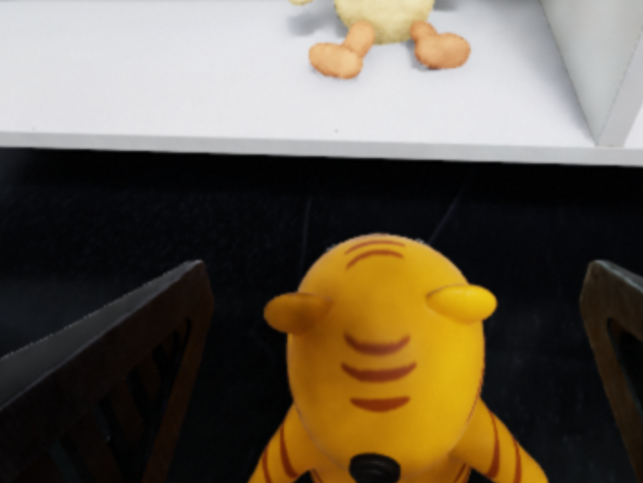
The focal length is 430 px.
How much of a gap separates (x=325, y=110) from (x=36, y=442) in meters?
0.194

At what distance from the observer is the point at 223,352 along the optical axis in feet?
0.855

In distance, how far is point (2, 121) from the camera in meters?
0.258

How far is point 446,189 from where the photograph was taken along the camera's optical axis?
0.986ft

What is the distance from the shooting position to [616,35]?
0.513 ft

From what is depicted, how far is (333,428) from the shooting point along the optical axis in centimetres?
11.3

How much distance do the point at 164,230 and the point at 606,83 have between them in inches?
11.11

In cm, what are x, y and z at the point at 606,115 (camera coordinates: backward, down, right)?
(-17.1, -5.6, 12.8)

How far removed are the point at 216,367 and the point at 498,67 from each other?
0.230 meters

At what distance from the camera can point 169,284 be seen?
88 millimetres

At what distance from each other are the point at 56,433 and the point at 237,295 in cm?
21.6

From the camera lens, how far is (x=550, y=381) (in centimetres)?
22.1

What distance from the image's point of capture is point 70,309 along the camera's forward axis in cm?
29.3

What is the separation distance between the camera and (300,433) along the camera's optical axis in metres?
0.155

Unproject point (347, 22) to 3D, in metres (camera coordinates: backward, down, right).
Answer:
(-0.246, -0.136, 0.016)

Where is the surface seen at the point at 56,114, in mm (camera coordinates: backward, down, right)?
(-256, -75, -146)
